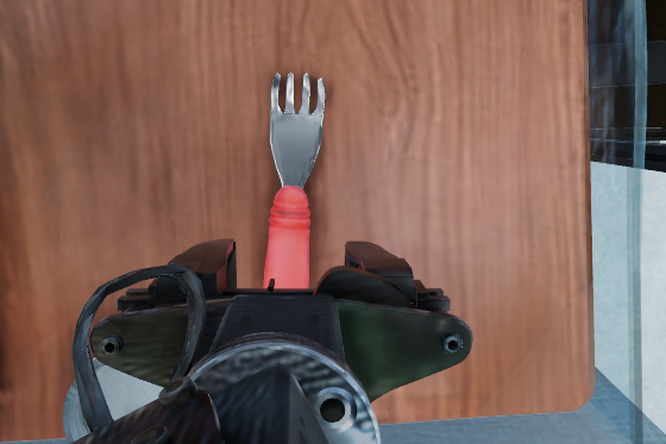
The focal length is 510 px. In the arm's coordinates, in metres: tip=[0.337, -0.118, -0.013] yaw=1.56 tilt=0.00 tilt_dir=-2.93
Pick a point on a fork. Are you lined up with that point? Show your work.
Fork: pixel (282, 258)
Spot straight below the gripper: (293, 245)
Error right in the image ≈ -0.005 m
Error up in the image ≈ -0.006 m
Image right, in the arm's axes = (cos(yaw), sin(yaw)) = (cos(1.56), sin(1.56)) = (0.011, 1.000)
Image up, in the arm's axes = (-sin(yaw), cos(yaw)) = (-1.000, 0.011)
Move = error right * image right + error up * image up = -0.005 * (0.011, 1.000) + (-0.006) * (-1.000, 0.011) = (0.006, -0.005) m
Target = tip + move = (0.337, -0.118) + (0.006, -0.005) = (0.343, -0.123) m
Length of the move = sqrt(0.006^2 + (-0.005)^2) = 0.008 m
Lined up (within 0.02 m)? 0.008 < 0.02, so yes
